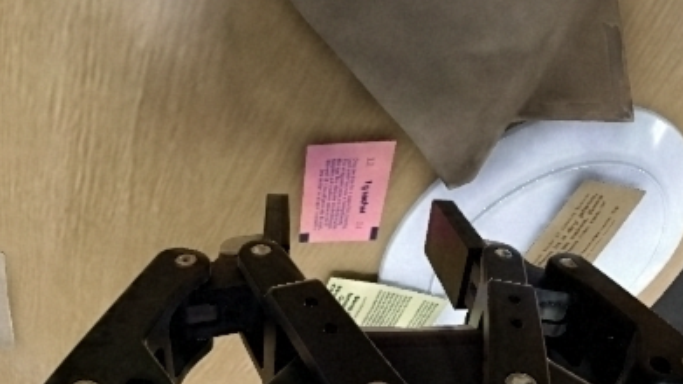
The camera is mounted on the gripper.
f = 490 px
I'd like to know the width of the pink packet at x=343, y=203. It's about 34 mm across.
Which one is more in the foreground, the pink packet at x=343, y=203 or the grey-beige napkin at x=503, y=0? Closer: the grey-beige napkin
